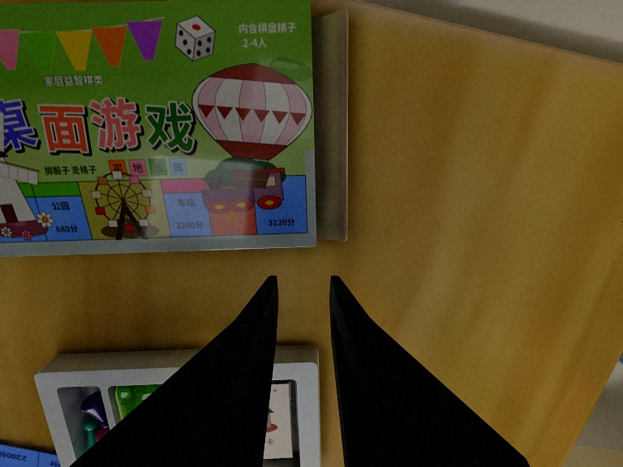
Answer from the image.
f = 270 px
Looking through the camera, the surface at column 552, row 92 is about 15.5 centimetres away.
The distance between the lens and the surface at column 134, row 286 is 17.7 centimetres.
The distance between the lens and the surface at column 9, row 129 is 13.1 centimetres.
